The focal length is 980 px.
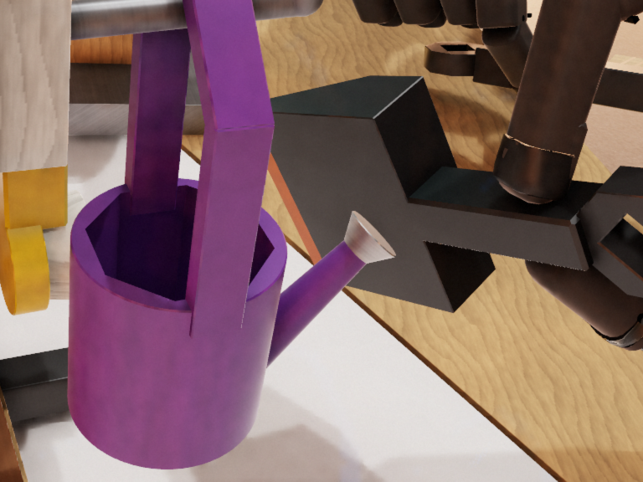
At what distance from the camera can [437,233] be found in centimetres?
24.6

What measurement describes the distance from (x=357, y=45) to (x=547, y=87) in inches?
13.67

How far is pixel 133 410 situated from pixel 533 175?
98 mm

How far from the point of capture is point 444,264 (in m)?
0.26

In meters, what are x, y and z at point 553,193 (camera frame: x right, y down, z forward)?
(0.051, -0.010, 0.216)

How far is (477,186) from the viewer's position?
0.24 metres

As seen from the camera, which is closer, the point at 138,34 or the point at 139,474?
the point at 138,34

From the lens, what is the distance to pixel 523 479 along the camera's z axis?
12.46 inches

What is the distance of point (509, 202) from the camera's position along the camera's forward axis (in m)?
0.23

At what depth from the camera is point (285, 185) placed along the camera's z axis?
28.4cm

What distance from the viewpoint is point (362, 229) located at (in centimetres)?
20.7

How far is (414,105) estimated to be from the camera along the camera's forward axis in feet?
0.80

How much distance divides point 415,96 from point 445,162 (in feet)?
0.07

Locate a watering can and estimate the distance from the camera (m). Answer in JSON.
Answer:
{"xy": [200, 353], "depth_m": 0.181}

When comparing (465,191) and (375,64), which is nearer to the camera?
(465,191)

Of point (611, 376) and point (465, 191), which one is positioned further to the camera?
point (611, 376)

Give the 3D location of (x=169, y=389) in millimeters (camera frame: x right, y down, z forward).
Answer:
(-29, 28, 185)
